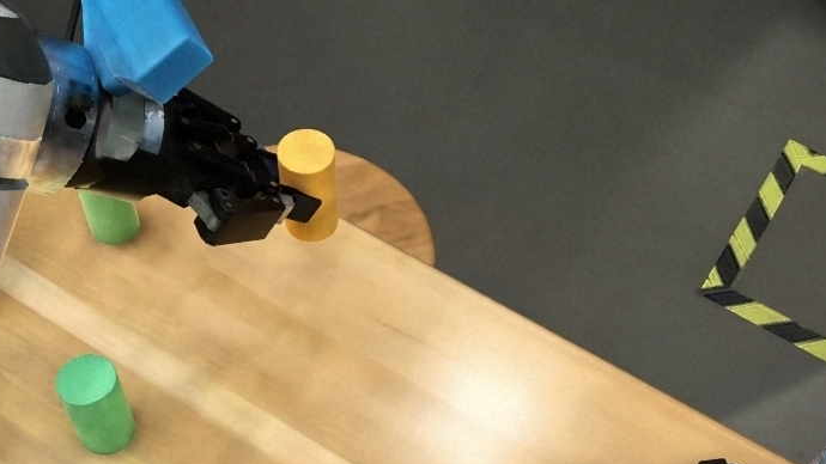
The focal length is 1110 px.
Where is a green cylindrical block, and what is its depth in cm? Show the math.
Position in the image: (101, 429)
Opposite edges: (69, 417), (124, 392)
Size in pixels = sqrt((124 - 69)^2 + (417 - 392)^2) = 60 px
Real size ≈ 3.8 cm
Distance = focal length * real size / size in pixels = 1110 * 3.8 / 60 = 70.3 cm
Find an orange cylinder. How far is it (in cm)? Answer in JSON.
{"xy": [295, 152], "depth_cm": 71.4}
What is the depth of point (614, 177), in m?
2.273
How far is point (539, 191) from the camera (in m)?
2.242
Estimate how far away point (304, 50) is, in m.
2.412
